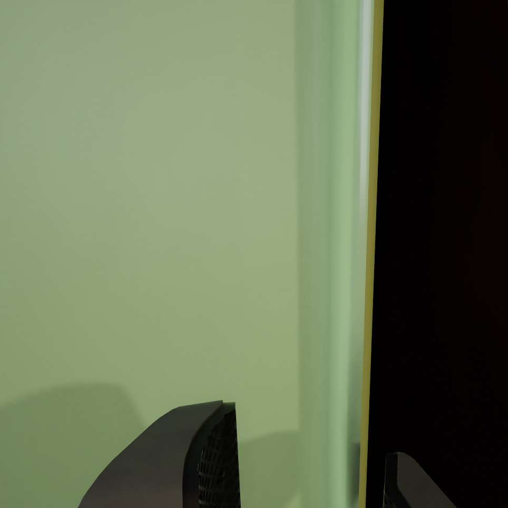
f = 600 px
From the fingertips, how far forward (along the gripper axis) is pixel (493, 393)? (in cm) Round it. 1 cm forward.
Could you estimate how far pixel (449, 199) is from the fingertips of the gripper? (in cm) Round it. 7 cm away.
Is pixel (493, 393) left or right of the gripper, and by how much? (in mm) About 44 mm to the right, I think.
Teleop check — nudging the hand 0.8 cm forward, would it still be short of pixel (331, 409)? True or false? true
